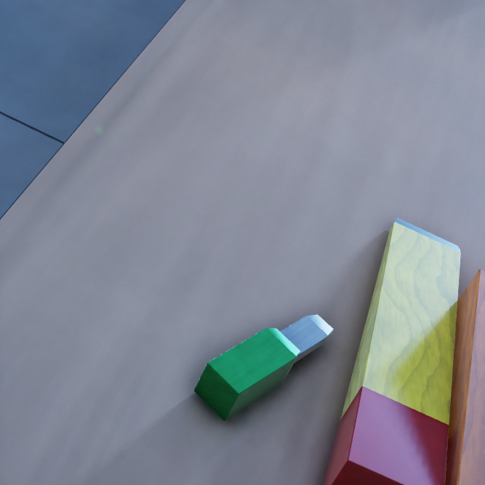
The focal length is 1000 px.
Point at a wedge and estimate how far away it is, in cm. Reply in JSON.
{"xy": [378, 446], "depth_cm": 25.1}
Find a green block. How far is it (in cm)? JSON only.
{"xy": [237, 372], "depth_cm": 25.9}
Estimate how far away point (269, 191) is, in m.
0.340
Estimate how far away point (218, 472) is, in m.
0.250
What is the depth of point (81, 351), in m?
0.262
